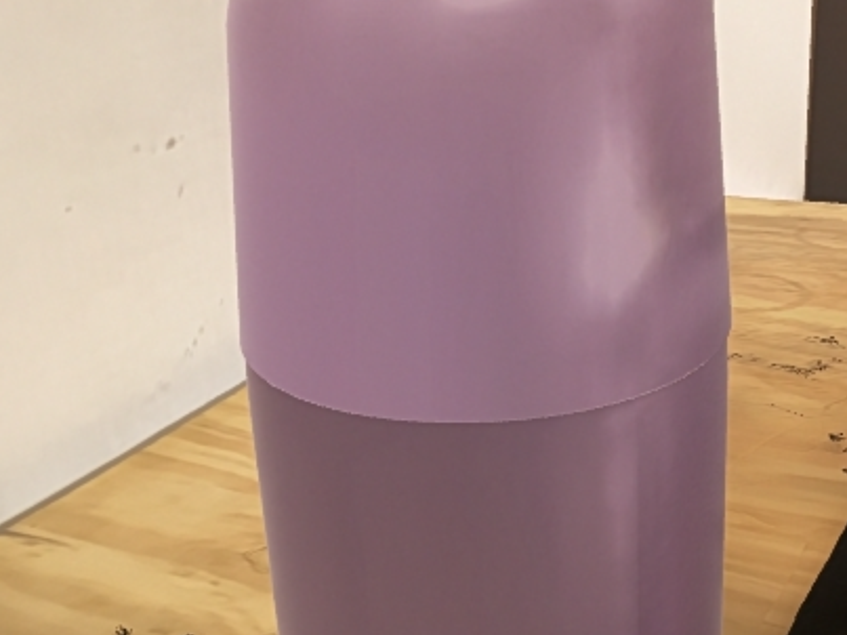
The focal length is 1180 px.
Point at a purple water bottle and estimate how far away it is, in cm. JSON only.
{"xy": [507, 562], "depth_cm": 14.5}
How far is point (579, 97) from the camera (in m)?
0.13
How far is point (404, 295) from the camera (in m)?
0.14
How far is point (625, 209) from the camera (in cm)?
13.7
